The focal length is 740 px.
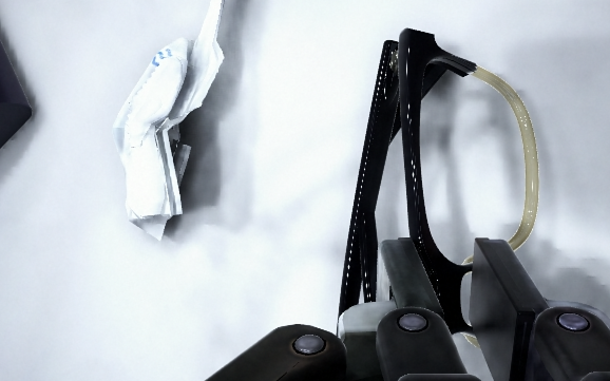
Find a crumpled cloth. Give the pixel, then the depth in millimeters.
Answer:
[139,149], 238 millimeters

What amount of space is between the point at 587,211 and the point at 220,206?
117 mm

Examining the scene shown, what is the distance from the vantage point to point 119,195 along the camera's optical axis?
269 millimetres

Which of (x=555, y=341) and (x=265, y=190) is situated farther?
(x=265, y=190)

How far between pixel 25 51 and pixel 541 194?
0.713ft

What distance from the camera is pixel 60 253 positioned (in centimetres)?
28.1

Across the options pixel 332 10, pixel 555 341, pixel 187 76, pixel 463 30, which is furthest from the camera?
pixel 187 76

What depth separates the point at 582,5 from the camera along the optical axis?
0.19m

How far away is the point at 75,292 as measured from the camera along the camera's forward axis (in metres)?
0.28

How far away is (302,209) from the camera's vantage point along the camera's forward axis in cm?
23.0

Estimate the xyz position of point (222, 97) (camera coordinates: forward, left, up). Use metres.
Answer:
(0.251, 0.028, 0.032)

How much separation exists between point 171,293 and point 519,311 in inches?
5.77

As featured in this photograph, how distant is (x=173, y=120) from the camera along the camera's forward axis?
0.23m

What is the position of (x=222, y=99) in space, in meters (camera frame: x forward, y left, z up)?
(0.250, 0.028, 0.031)

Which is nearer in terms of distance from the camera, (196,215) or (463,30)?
(463,30)

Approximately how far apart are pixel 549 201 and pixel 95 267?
0.16 meters

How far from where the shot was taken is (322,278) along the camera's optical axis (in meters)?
0.22

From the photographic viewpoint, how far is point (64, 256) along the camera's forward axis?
0.28 m
